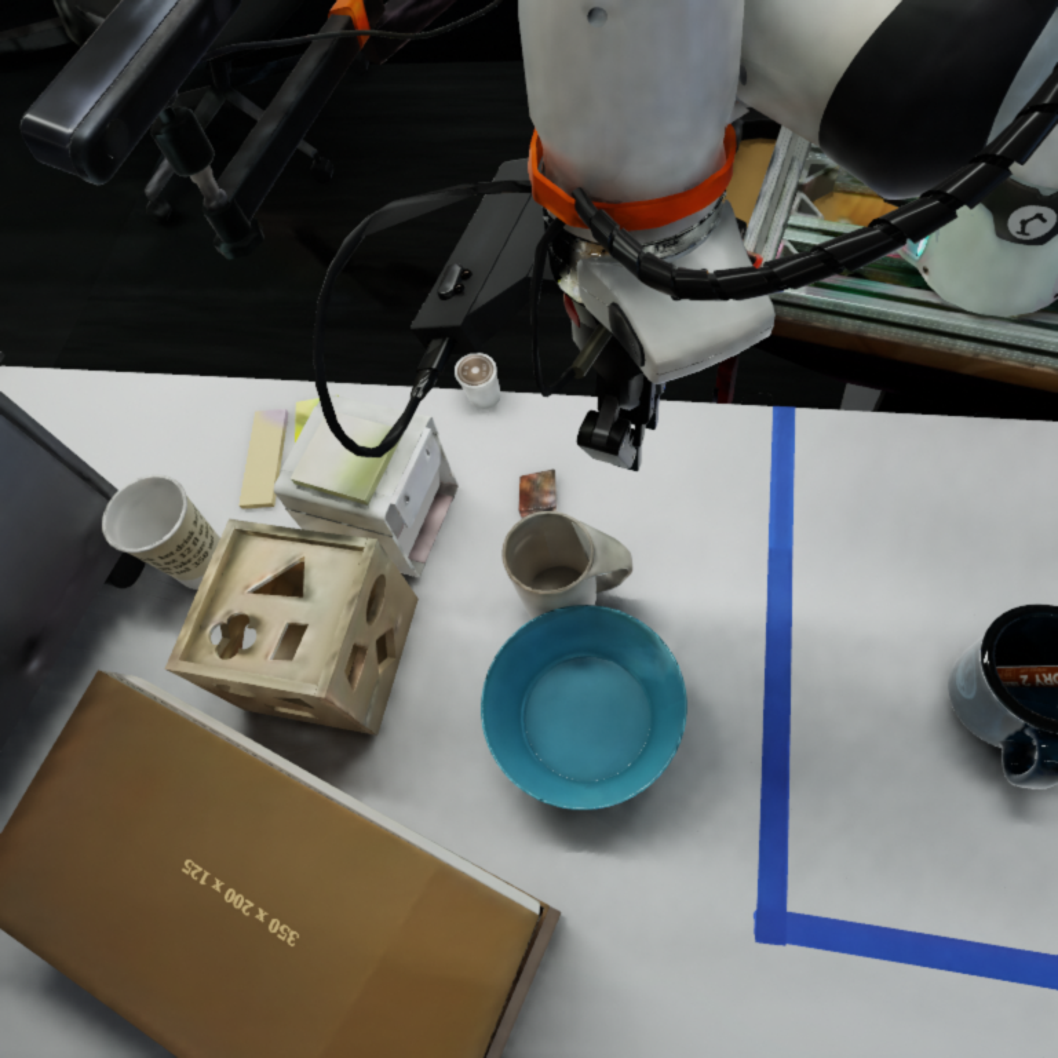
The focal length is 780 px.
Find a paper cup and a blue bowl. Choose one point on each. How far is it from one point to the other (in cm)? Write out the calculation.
Paper cup: pixel (174, 537), depth ~ 73.9 cm
Blue bowl: pixel (605, 677), depth ~ 74.1 cm
Offset across the image ~ 42.7 cm
Depth offset = 74.1 - 73.9 = 0.2 cm
Total distance = sqrt(offset across the image**2 + depth offset**2) = sqrt(42.7**2 + 0.2**2) = 42.7 cm
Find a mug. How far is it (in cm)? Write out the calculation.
Pixel: (559, 558)
Edge pixels: (512, 584), (609, 536)
Size in the image = sqrt((609 - 512)**2 + (584 - 536)**2) = 108 px
True size ~ 9.8 cm
Distance from the camera = focal length * true size / size in the image = 780 * 9.8 / 108 = 70.8 cm
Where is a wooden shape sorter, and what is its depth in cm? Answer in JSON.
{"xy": [269, 613], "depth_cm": 66.8}
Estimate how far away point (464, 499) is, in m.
0.849
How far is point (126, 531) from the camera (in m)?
0.773
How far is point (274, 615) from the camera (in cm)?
66.7
